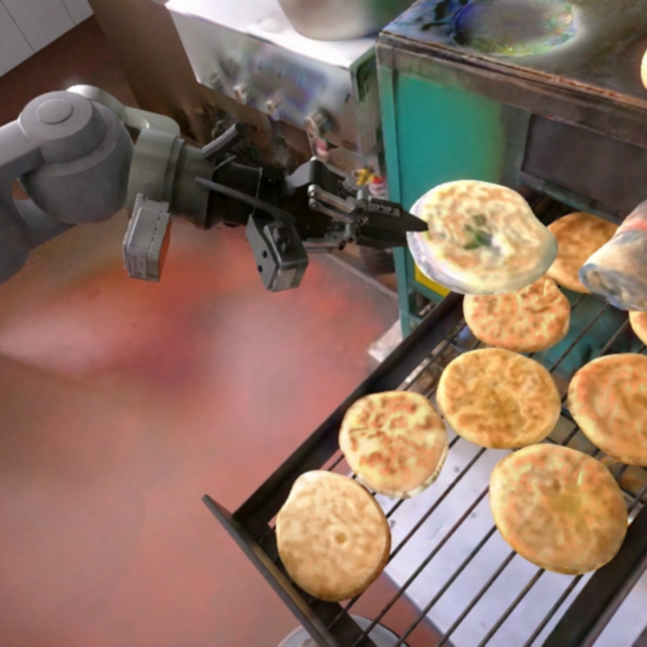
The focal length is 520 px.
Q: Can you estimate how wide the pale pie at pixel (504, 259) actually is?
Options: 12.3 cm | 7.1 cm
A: 12.3 cm
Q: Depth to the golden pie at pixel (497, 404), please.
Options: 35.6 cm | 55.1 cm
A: 55.1 cm
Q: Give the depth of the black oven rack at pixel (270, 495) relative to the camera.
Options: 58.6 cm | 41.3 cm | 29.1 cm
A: 58.6 cm
